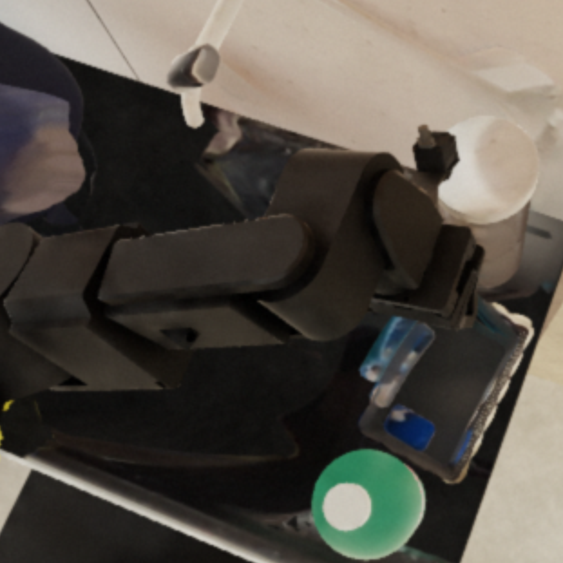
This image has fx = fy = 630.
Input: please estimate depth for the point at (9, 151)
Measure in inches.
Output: approx. 26.5 inches
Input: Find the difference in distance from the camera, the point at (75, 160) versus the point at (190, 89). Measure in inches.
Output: approx. 5.3 inches
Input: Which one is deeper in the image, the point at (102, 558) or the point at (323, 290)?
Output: the point at (102, 558)
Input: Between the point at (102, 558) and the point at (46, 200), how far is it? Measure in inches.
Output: approx. 38.7 inches
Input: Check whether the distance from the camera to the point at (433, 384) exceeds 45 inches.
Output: no
